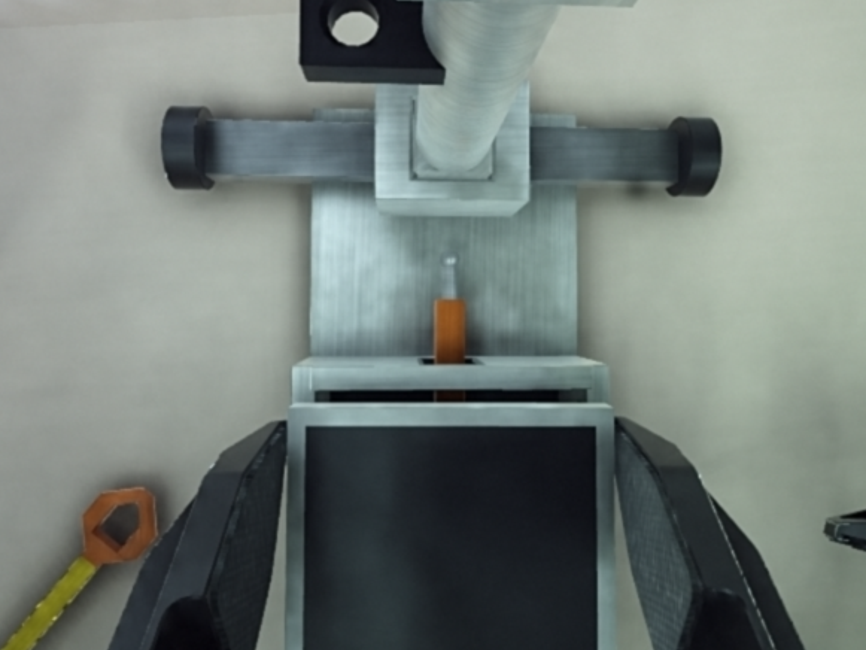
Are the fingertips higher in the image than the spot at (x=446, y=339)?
No.
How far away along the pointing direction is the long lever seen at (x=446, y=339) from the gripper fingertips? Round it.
4 cm from the fingertips.
